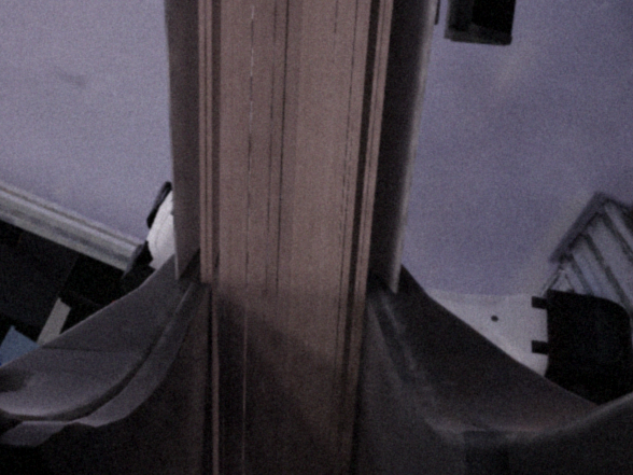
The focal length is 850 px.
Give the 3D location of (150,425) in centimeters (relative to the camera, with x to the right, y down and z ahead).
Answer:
(-1.5, 1.7, 7.5)

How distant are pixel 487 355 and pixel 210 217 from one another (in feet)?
0.127

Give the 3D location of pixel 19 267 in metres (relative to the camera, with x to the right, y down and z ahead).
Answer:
(-0.383, 0.039, 1.083)

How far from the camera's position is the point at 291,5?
0.096 meters

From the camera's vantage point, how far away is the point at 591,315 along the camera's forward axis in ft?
2.021

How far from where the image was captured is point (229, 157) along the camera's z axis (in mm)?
104

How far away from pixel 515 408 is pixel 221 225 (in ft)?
0.159

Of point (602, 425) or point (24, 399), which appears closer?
point (602, 425)

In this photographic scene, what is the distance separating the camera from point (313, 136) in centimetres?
10.2

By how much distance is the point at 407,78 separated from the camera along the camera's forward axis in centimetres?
10.4

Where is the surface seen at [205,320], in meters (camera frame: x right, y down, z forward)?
(-0.015, 0.011, 0.110)

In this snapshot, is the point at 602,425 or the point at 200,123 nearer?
the point at 602,425

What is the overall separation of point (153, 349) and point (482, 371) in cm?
3.4

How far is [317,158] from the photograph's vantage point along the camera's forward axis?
0.339 ft

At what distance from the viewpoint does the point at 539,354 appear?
59.7cm

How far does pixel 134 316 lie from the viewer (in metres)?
0.097

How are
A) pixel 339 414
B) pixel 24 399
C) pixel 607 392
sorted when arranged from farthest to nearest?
pixel 607 392 > pixel 339 414 > pixel 24 399

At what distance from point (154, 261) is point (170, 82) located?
19.35 inches

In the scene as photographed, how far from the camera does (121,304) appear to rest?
0.102 metres

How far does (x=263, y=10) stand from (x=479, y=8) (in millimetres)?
227

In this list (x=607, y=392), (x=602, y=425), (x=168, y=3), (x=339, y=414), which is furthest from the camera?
(x=607, y=392)

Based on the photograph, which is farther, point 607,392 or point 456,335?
point 607,392
